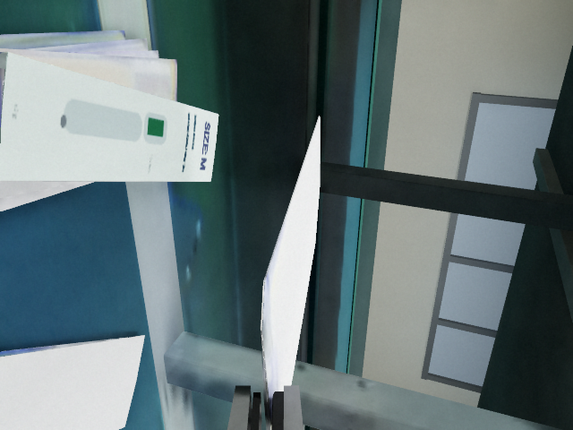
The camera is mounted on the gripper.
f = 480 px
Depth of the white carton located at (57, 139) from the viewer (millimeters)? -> About 210 millimeters
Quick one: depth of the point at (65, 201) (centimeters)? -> About 30.7 centimeters
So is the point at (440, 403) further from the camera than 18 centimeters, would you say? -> Yes
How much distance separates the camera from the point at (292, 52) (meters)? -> About 0.657 meters
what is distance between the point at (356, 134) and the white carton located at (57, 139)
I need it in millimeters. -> About 945 millimeters
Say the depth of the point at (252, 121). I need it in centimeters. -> About 56.8 centimeters
